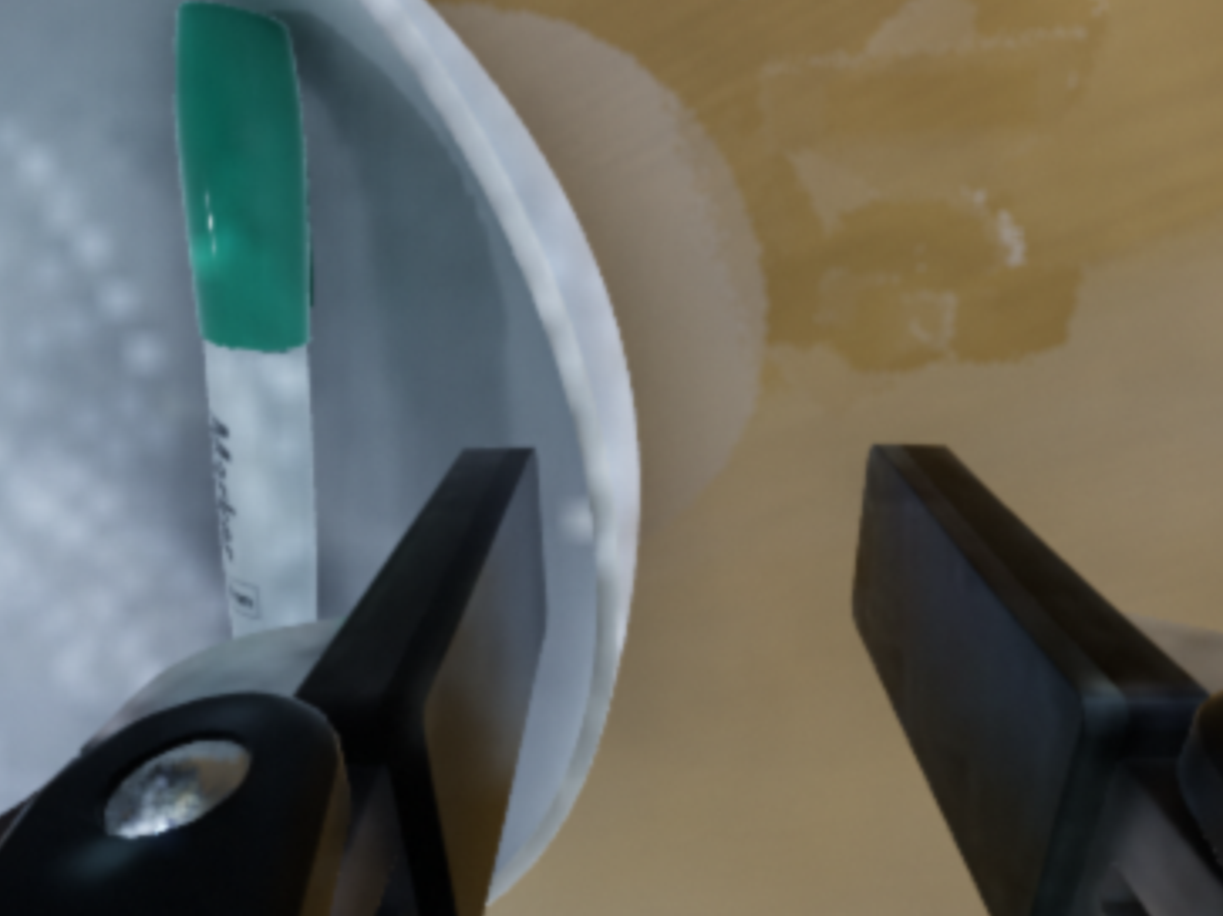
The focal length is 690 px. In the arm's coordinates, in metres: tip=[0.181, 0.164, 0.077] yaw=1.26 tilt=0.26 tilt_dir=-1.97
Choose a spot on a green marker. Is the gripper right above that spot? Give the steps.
Green marker: pixel (264, 459)
Where the gripper would land: (767, 387)
Gap right in the picture ≈ -0.087 m
Gap up in the picture ≈ -0.010 m
Picture right, in the arm's axes = (cos(yaw), sin(yaw)) = (cos(1.26), sin(1.26)) = (0.306, 0.952)
Picture up, in the arm's axes = (-sin(yaw), cos(yaw)) = (-0.952, 0.306)
Move = gap right × picture right + gap up × picture up = -0.087 × (0.306, 0.952) + (-0.010) × (-0.952, 0.306) = (-0.017, -0.086) m
New position = tip + move = (0.181, 0.164) + (-0.017, -0.086) = (0.164, 0.078) m
Length of the move = √((-0.017)² + (-0.086)²) = 0.088 m
Lined up (within 0.02 m)? 0.088 ≥ 0.02, so no
